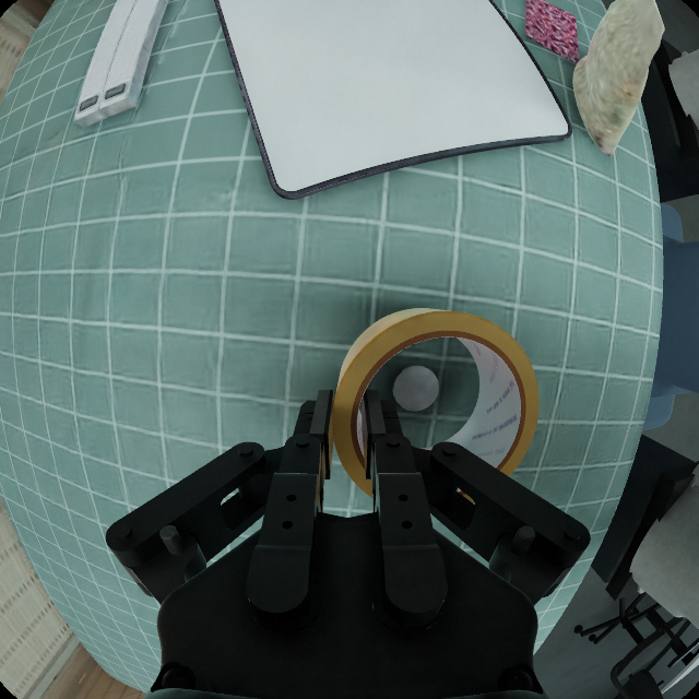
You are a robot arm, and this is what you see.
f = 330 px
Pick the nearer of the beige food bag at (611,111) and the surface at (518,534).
The surface at (518,534).
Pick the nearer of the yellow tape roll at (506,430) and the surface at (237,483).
The surface at (237,483).
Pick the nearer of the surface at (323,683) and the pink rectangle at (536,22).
The surface at (323,683).
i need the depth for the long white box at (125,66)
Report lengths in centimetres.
Roughly 14.9 cm.
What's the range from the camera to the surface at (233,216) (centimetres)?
Roughly 18.8 cm.
